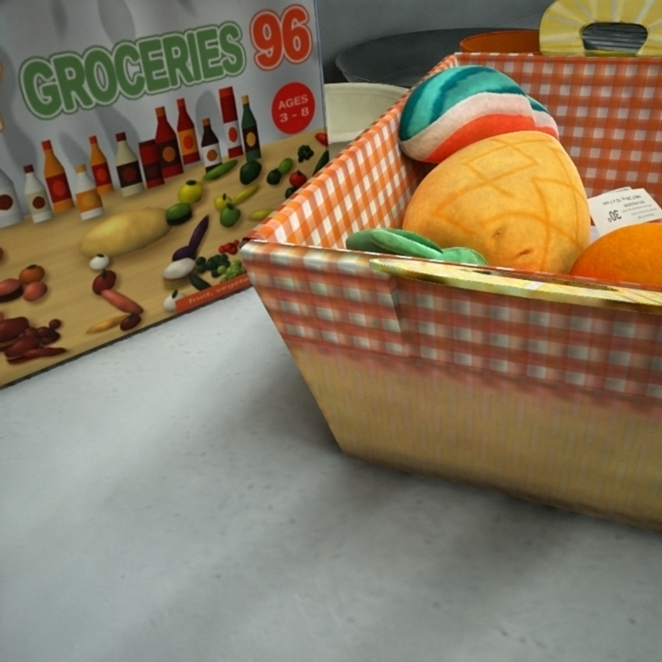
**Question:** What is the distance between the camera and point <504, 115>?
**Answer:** 12.9 inches

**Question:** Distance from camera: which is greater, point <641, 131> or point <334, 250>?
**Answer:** Point <641, 131>

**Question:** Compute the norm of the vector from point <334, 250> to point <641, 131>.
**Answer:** 10.2 inches

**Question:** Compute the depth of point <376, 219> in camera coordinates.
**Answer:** 11.7 inches

